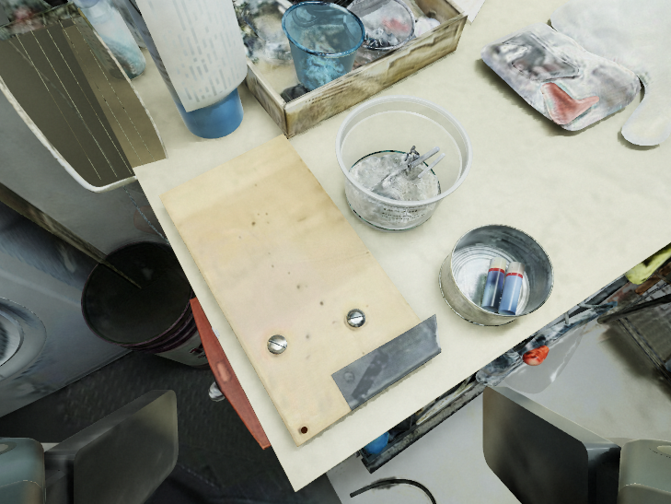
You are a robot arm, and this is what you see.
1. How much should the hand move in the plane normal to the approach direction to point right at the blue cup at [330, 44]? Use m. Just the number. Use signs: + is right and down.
-0.001, -0.311
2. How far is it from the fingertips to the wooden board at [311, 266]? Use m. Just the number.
0.201
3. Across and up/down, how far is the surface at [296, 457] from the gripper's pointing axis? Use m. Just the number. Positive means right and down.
-0.027, 0.094
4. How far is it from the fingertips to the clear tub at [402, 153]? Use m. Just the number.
0.319
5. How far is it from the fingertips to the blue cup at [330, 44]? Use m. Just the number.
0.414
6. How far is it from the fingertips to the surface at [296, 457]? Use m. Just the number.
0.184
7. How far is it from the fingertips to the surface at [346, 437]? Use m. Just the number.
0.181
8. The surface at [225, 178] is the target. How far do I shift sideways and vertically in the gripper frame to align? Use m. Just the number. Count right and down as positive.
-0.103, -0.147
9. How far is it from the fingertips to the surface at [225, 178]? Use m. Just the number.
0.286
